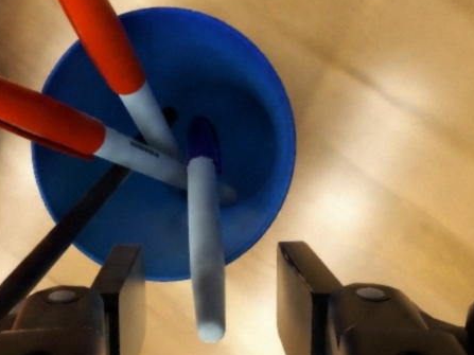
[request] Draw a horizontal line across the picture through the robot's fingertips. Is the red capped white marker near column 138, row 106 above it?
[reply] yes
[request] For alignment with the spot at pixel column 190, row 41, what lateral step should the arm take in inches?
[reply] left by 0.2 inches
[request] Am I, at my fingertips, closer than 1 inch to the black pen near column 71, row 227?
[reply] no
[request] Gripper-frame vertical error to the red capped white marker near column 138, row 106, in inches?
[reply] up by 1.7 inches
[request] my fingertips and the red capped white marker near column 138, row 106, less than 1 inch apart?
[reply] no
